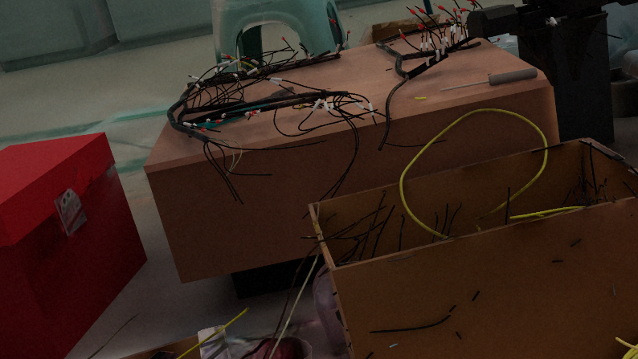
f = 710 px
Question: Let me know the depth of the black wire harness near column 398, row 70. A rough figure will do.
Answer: The camera's distance to the black wire harness near column 398, row 70 comes out to 1.3 m.

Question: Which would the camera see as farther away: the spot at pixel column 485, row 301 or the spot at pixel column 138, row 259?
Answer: Of the spot at pixel column 485, row 301 and the spot at pixel column 138, row 259, the camera is farther from the spot at pixel column 138, row 259.

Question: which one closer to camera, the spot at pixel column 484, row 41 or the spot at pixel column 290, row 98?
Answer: Of the spot at pixel column 484, row 41 and the spot at pixel column 290, row 98, the shallower in depth is the spot at pixel column 290, row 98.

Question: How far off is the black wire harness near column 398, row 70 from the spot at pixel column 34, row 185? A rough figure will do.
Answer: The spot at pixel column 34, row 185 and the black wire harness near column 398, row 70 sit about 0.7 m from each other.

